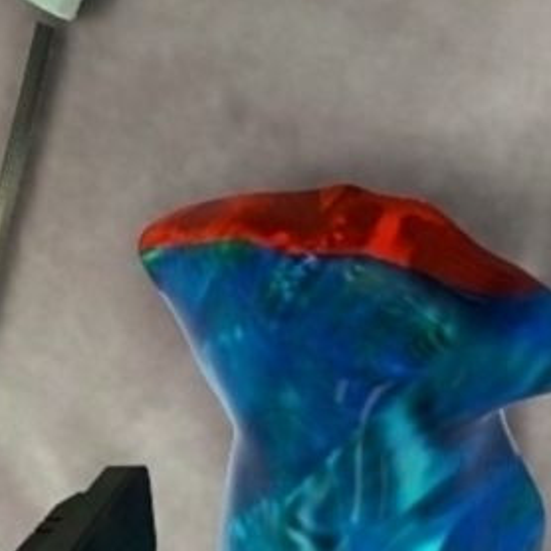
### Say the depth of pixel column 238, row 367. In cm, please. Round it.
Depth: 15 cm.

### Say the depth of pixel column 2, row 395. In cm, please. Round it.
Depth: 21 cm.

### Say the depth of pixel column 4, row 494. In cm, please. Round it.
Depth: 22 cm.

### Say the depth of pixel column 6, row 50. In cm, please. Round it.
Depth: 20 cm.

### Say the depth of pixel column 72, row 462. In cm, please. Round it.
Depth: 21 cm.

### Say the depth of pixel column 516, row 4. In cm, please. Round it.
Depth: 18 cm.

